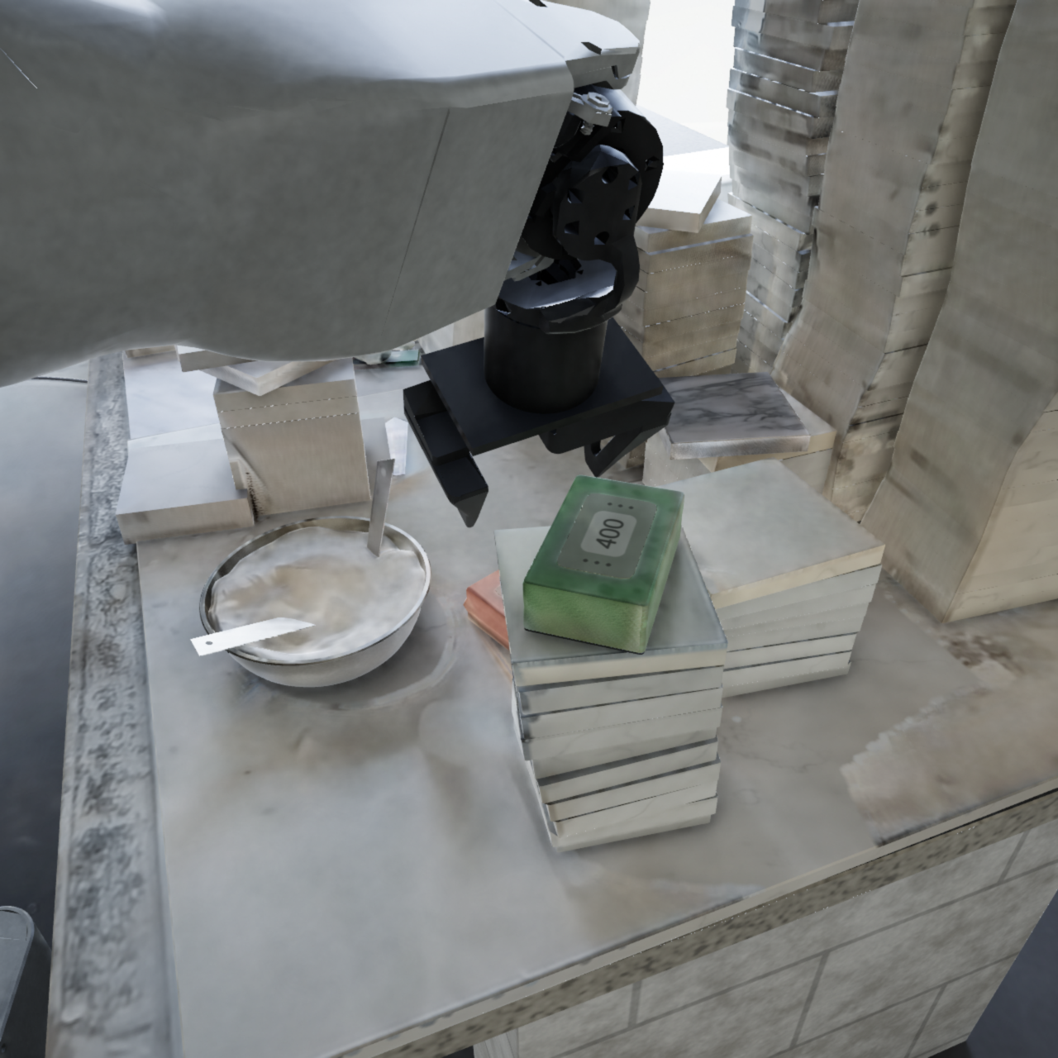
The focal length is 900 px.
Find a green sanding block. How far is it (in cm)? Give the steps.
Position in the image: (615, 526)
Edge pixels: (539, 547), (668, 574)
Apparent span = √((668 − 539)² + (574 − 547)²) = 132 px
Actual span ≈ 6.5 cm
Distance from the camera = focal length × actual span / apparent span = 900 × 6.5 / 132 = 44.3 cm
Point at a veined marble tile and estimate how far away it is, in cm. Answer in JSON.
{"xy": [736, 398], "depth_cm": 68.7}
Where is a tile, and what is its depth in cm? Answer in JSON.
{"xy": [211, 497], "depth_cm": 71.7}
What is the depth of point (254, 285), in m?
0.245
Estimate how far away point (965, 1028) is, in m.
1.157
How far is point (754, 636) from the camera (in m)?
0.554
